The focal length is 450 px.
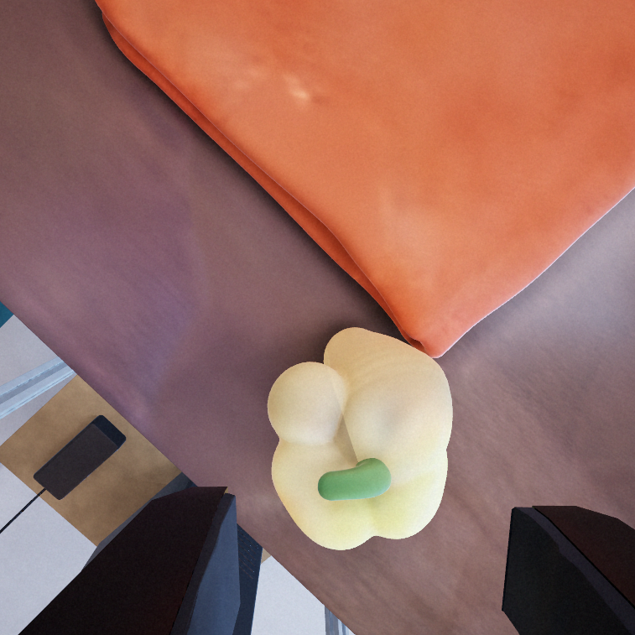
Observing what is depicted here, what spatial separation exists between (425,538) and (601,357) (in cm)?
9.1

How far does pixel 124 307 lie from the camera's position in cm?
15.0

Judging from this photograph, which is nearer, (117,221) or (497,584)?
(117,221)

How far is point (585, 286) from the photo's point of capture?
153 mm

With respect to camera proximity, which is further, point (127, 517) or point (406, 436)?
point (127, 517)

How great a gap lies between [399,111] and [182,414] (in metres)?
0.120

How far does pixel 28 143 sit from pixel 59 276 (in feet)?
0.135

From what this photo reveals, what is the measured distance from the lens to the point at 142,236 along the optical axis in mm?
146

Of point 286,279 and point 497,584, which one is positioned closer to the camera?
point 286,279

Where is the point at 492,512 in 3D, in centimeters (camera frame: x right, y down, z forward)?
(6.5, 7.3, 16.9)

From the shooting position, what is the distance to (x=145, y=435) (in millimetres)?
159

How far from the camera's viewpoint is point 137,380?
6.11 inches

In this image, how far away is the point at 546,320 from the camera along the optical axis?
6.09 inches

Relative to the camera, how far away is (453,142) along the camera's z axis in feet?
0.418

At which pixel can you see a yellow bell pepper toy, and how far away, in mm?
(366, 403), 104 mm

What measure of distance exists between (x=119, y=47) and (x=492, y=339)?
14.7 centimetres

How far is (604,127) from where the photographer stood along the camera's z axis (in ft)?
0.425

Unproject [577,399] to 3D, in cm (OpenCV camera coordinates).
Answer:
(9.2, 2.9, 16.1)
